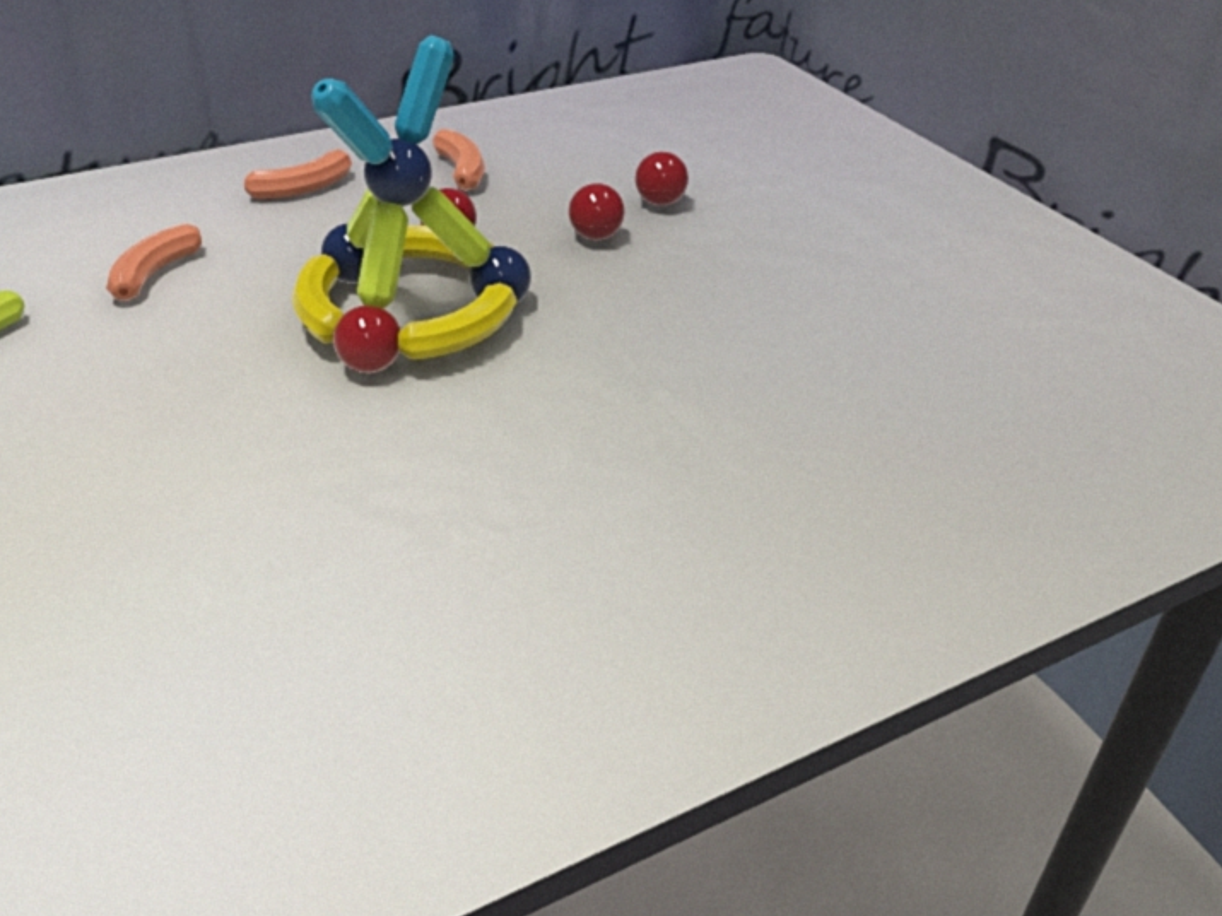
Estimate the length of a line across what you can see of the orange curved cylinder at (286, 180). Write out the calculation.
True size ≈ 7.5 cm
Opposite edges: (244, 191), (352, 163)
Apparent size = √((352 - 244)² + (191 - 163)²) = 112 px
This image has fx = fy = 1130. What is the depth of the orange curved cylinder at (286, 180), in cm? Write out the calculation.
Distance = focal length · true size / apparent size = 1130 · 7.5 / 112 = 75.7 cm
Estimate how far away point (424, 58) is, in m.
0.570
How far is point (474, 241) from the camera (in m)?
0.612
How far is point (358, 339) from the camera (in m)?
0.568
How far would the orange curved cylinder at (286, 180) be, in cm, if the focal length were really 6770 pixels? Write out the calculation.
Distance = focal length · true size / apparent size = 6770 · 7.5 / 112 = 453.3 cm
